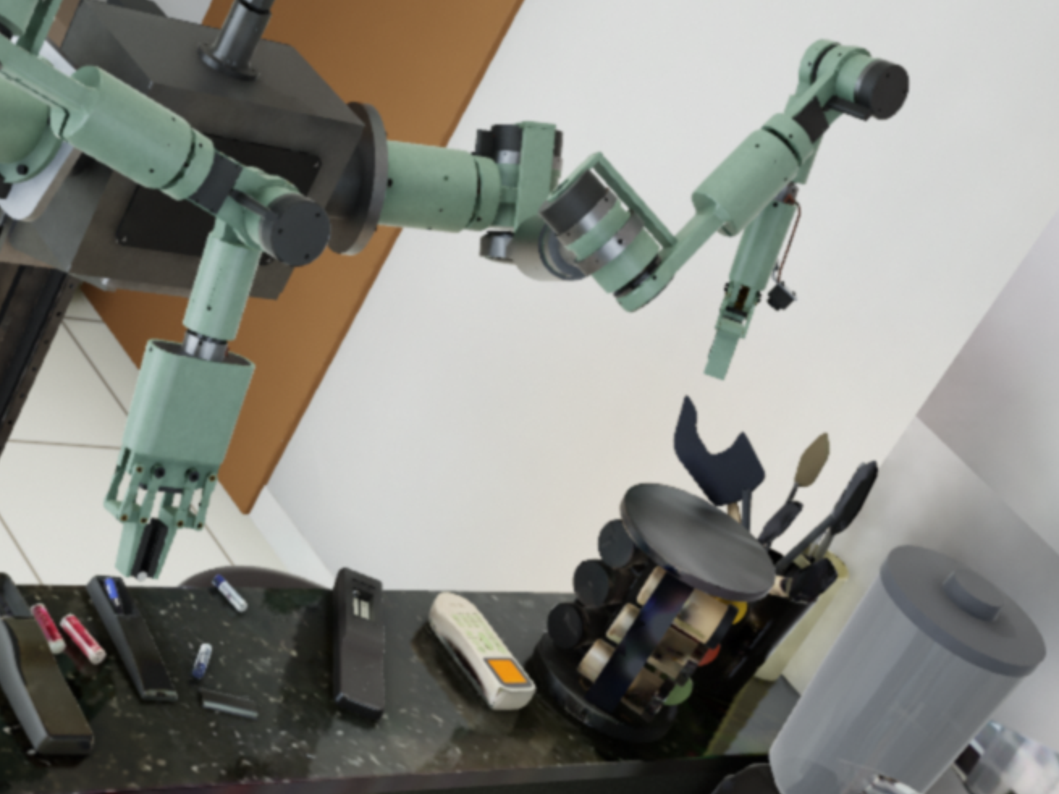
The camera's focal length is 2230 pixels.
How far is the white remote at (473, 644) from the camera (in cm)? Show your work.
Real size ≈ 14.4 cm
Endpoints: (437, 596), (521, 708)
Size in pixels = √((521 - 437)² + (708 - 596)²) = 140 px
Depth = focal length × real size / size in pixels = 2230 × 14.4 / 140 = 229.4 cm
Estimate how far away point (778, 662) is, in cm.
247.0
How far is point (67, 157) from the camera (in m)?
2.144
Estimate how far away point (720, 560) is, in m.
2.170
